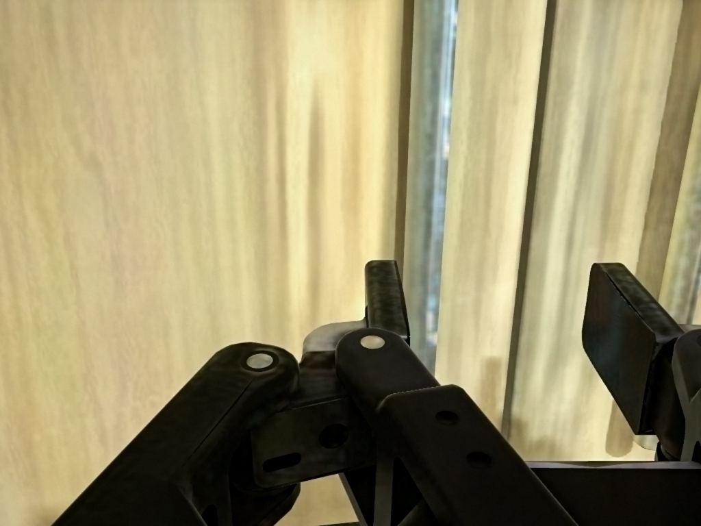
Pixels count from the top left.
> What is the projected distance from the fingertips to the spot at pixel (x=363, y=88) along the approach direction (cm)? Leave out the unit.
8.5
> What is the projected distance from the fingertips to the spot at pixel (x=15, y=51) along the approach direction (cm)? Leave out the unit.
7.0
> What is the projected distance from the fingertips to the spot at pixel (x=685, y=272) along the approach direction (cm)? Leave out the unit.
6.9
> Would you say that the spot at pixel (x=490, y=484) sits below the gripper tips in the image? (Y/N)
Y
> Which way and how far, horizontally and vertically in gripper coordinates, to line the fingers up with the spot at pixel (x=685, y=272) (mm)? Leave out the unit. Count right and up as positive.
+79, -25
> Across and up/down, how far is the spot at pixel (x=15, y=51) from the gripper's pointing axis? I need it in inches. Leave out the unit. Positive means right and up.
-5.1, +1.8
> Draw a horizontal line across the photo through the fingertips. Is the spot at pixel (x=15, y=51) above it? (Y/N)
Y
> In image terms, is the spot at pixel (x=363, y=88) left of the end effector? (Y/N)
Y
